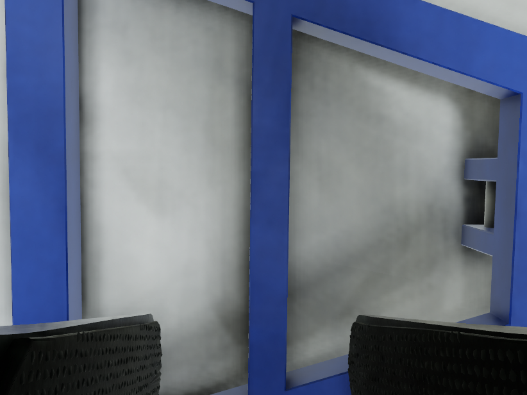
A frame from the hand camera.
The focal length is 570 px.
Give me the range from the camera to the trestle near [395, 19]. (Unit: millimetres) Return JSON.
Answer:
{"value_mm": 113}
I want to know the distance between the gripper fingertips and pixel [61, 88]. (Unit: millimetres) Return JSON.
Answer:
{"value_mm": 58}
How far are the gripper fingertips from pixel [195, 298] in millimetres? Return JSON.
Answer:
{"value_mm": 40}
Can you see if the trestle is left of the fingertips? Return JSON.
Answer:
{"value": false}
